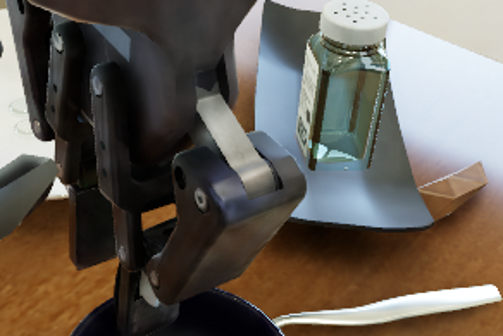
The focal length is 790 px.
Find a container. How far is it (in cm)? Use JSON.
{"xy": [333, 85], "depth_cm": 46.3}
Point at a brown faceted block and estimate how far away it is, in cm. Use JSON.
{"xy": [452, 195], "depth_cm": 48.4}
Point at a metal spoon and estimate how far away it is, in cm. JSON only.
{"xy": [357, 314], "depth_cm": 40.7}
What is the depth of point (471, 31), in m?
2.058
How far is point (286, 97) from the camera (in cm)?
57.1
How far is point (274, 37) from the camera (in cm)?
61.9
